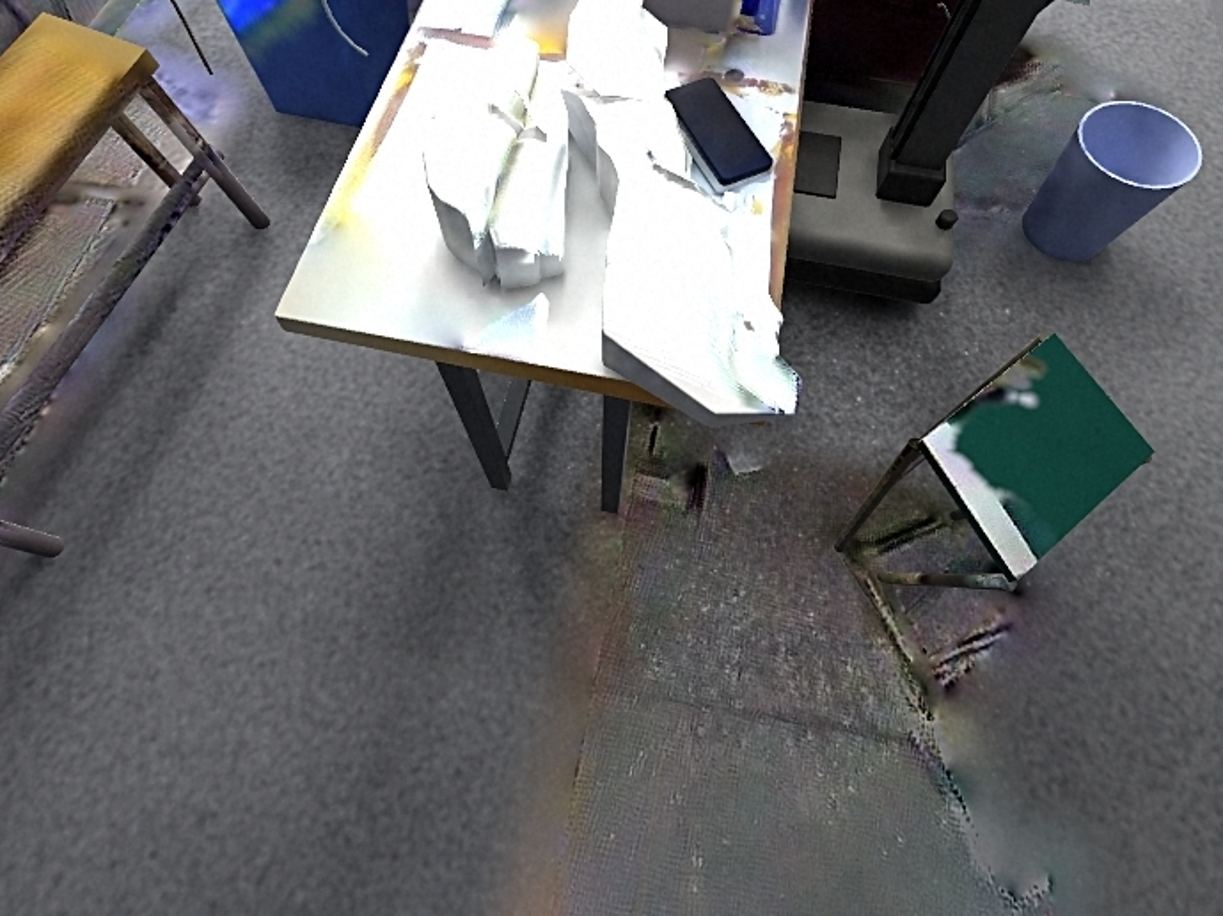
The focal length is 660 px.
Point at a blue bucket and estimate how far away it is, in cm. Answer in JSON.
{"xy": [1115, 141], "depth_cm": 166.4}
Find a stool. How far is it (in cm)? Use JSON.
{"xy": [1023, 494], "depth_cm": 101.3}
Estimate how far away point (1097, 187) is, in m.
1.533
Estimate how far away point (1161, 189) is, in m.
1.482
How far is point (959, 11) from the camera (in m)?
1.259
